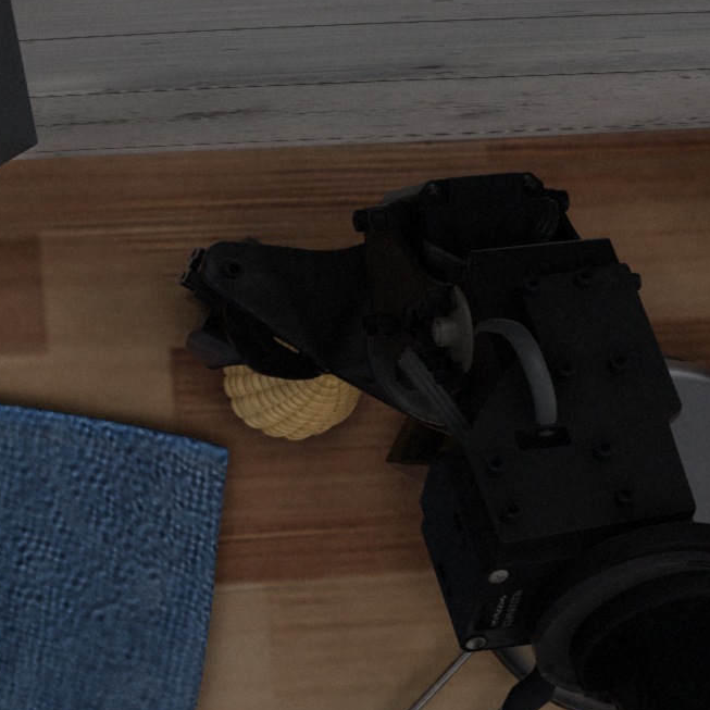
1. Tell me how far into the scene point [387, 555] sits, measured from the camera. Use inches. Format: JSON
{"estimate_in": 39}
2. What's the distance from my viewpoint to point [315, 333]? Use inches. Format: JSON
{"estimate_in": 36}
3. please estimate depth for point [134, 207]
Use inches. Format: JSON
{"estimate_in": 39}
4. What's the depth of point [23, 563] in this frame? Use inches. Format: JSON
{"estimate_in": 38}
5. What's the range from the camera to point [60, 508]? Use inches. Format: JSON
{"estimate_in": 38}
